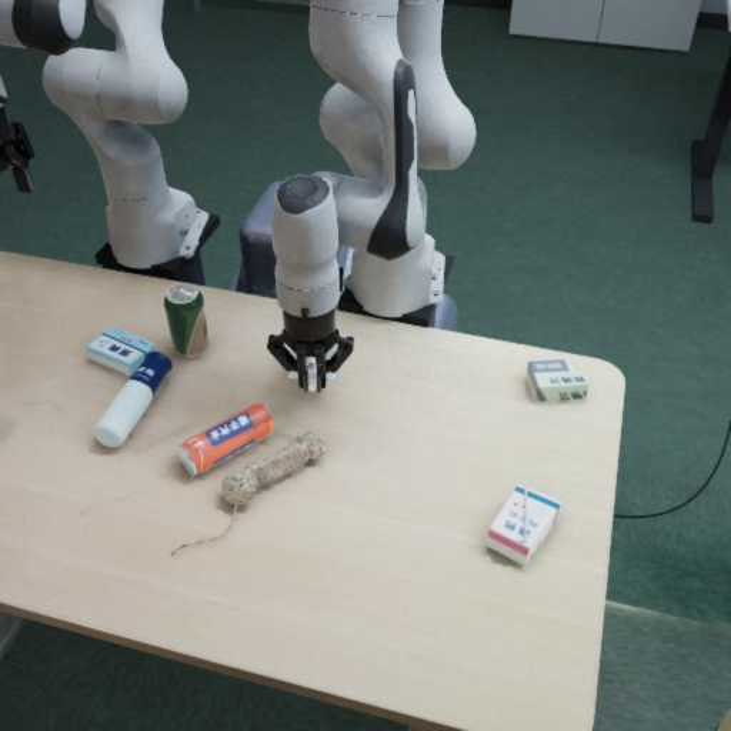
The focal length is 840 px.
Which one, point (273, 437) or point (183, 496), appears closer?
point (183, 496)

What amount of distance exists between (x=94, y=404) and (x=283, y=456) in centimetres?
35.1

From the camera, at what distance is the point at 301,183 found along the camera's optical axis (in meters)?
1.08

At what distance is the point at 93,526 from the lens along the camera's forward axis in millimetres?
1181

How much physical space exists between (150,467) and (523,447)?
56.5 centimetres

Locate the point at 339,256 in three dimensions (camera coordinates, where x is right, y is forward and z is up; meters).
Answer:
(-0.054, 1.719, 0.223)

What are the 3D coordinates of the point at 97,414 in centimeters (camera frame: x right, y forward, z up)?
(-42.8, 134.3, -7.9)

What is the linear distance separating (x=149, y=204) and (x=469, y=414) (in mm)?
707

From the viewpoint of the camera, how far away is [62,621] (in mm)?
1076

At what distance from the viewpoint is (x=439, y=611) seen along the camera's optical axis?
1.08 metres

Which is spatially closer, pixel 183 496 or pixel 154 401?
pixel 183 496

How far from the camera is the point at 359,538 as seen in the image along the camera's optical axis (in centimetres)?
116.2

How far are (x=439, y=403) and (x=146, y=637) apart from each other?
0.57m

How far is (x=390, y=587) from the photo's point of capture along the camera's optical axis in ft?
3.63

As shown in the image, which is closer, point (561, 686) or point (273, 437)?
point (561, 686)

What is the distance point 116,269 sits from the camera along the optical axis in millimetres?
1639

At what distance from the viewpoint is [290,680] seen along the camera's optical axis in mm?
1011
